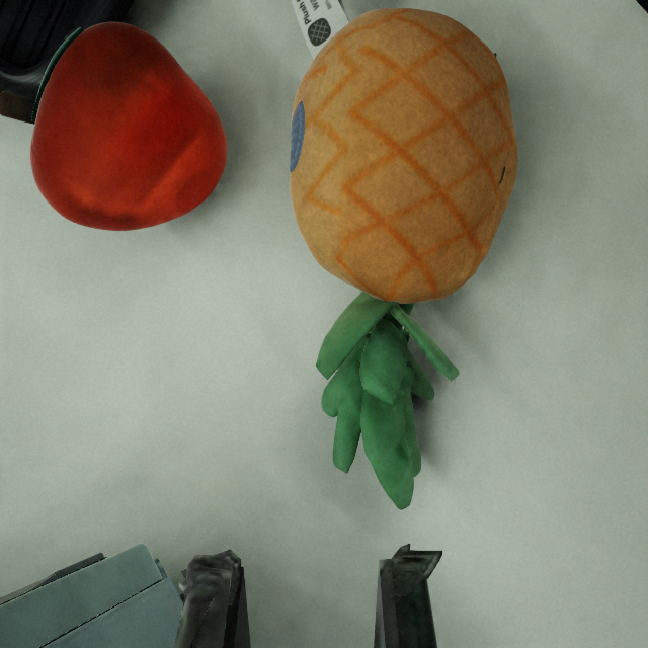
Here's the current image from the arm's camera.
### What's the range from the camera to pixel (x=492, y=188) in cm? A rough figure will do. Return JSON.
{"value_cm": 24}

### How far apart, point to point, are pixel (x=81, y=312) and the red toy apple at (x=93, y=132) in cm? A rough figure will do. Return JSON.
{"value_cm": 11}

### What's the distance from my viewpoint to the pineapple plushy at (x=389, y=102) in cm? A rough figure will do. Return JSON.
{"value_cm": 22}

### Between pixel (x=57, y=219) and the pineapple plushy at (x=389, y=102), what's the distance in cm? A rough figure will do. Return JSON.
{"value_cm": 21}

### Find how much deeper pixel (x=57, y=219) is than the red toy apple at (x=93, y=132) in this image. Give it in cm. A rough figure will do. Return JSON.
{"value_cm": 9}

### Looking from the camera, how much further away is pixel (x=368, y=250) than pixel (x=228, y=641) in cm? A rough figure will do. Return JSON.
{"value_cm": 14}

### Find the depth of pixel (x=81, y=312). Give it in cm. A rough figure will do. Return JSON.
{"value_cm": 35}

